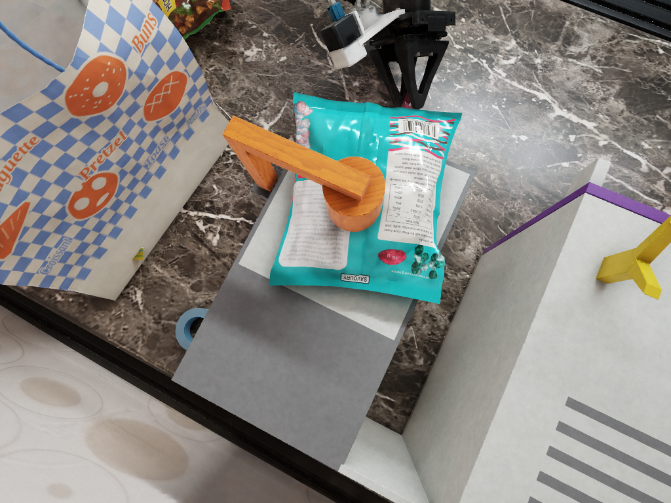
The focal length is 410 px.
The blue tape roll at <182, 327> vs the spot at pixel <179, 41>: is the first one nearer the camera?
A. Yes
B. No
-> B
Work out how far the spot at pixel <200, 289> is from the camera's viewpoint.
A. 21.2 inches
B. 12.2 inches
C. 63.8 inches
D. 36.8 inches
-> A
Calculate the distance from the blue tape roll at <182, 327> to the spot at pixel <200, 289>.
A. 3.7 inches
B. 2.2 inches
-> B
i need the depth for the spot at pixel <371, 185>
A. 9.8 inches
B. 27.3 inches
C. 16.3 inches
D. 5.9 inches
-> A
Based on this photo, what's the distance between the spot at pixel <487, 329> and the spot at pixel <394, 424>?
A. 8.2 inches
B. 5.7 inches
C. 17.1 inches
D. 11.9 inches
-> A
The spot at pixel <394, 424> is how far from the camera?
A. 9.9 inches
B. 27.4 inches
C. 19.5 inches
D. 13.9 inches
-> C
